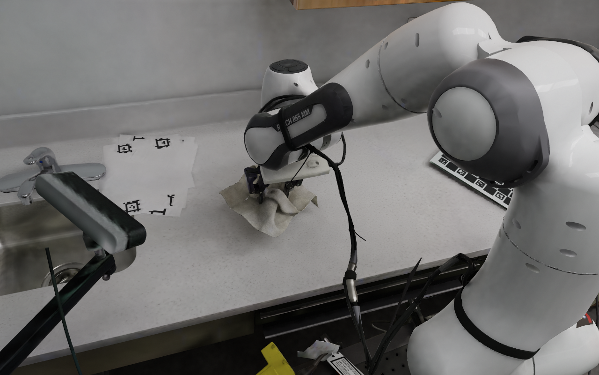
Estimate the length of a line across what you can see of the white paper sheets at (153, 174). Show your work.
True span: about 22.4 cm
Opposite edges: (105, 173), (191, 175)
Span in the image = sqrt((191 - 105)^2 + (175 - 173)^2) = 86 px
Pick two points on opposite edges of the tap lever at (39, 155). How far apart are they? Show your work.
True span: about 6.8 cm
Opposite edges: (29, 154), (56, 158)
Span in the image = sqrt((56 - 29)^2 + (158 - 154)^2) = 27 px
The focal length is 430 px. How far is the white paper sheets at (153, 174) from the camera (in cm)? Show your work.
Distance from the camera = focal length * true span / span in the image = 430 * 22.4 / 86 = 112.0 cm
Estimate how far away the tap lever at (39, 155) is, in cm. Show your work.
Distance from the camera = focal length * true span / span in the image = 430 * 6.8 / 27 = 108.3 cm
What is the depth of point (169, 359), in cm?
167.5
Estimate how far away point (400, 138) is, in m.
1.351
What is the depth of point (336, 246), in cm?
104.4
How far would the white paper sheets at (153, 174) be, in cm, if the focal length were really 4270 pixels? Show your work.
Distance from the camera = focal length * true span / span in the image = 4270 * 22.4 / 86 = 1112.2 cm
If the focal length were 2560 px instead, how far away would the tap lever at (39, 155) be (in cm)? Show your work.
Distance from the camera = focal length * true span / span in the image = 2560 * 6.8 / 27 = 644.7 cm
